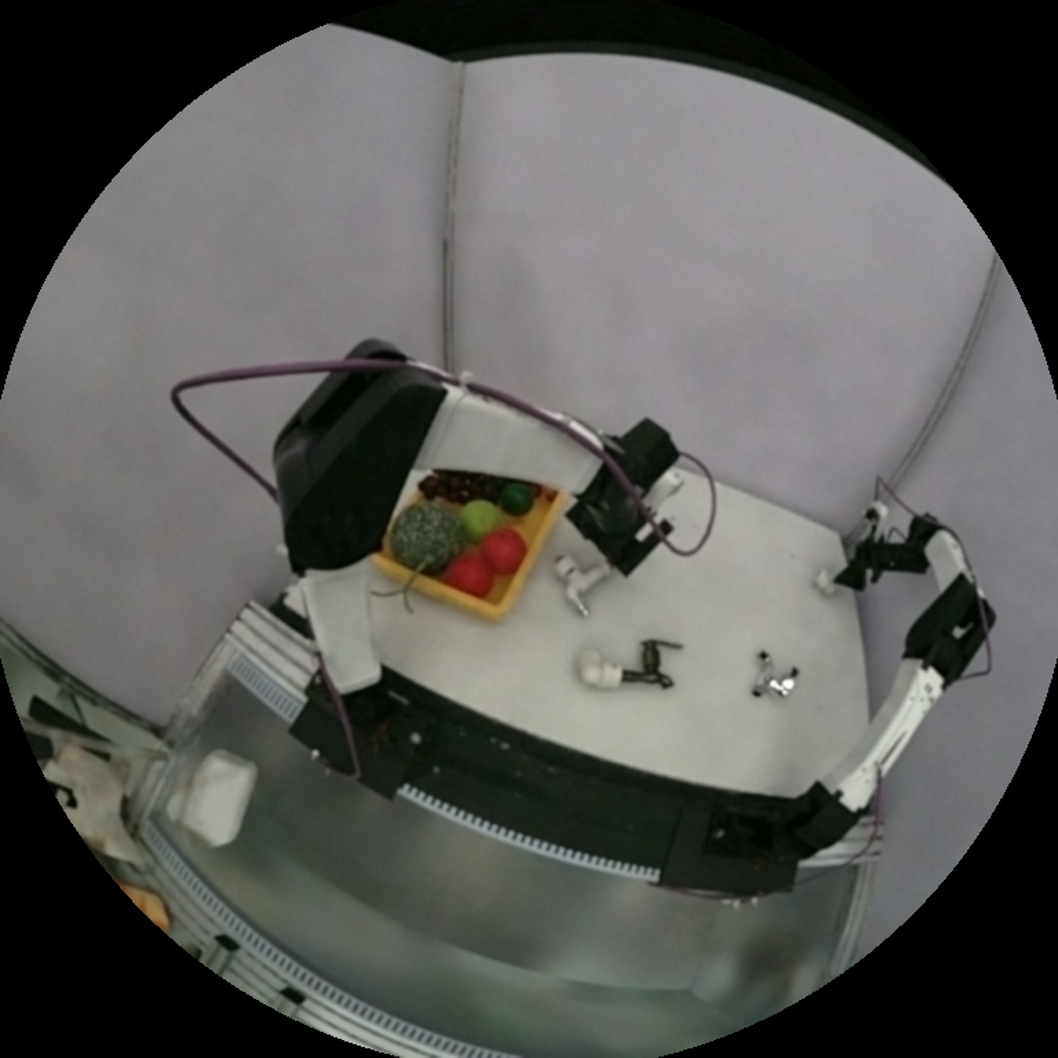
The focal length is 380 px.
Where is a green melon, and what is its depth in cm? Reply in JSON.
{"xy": [418, 531], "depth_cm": 52.2}
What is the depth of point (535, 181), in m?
0.53
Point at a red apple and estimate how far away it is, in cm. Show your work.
Location: (464, 580)
Endpoints: (449, 564), (494, 583)
Span in the image = √((494 - 449)² + (583 - 564)²) = 49 px
Real span ≈ 7.3 cm
Distance = focal length · real span / span in the image = 380 · 7.3 / 49 = 56.6 cm
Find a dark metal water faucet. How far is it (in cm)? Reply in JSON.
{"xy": [652, 659], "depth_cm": 50.8}
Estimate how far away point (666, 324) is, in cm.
66.0
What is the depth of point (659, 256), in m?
0.56
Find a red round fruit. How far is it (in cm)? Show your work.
Location: (513, 551)
Endpoints: (487, 534), (520, 567)
Span in the image = √((520 - 487)² + (567 - 534)²) = 47 px
Real span ≈ 7.1 cm
Distance = focal length · real span / span in the image = 380 · 7.1 / 47 = 57.4 cm
